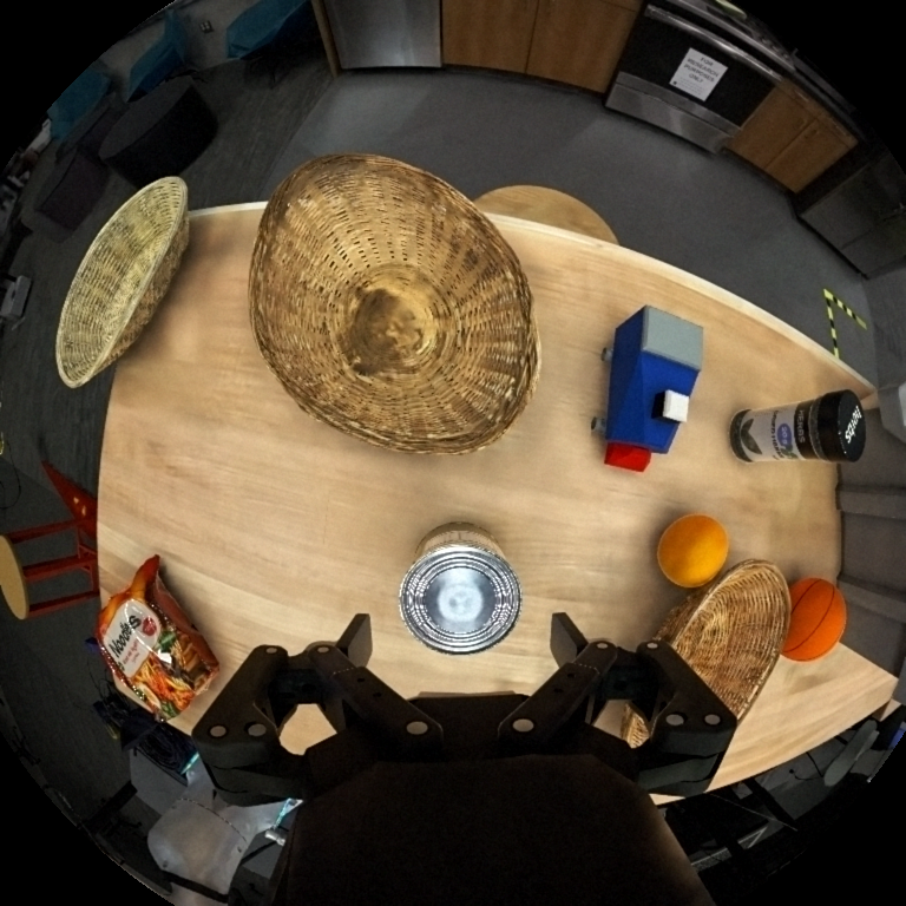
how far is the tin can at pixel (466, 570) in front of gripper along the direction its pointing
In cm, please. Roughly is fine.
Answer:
2 centimetres.
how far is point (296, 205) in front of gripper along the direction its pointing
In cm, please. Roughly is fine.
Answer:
4 centimetres.
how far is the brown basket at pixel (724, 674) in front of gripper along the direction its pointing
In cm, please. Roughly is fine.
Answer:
8 centimetres.
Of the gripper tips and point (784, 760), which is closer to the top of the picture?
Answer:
The gripper tips.
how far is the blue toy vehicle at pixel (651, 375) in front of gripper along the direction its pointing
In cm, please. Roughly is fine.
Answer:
3 centimetres.
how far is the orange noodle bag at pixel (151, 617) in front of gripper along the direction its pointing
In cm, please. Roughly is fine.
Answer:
6 centimetres.
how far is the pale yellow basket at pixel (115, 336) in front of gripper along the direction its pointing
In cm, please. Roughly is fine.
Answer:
3 centimetres.
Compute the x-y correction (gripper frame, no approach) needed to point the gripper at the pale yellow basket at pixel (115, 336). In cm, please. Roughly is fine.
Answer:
30 centimetres left, 19 centimetres up.
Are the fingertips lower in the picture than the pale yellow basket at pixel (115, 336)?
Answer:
Yes.
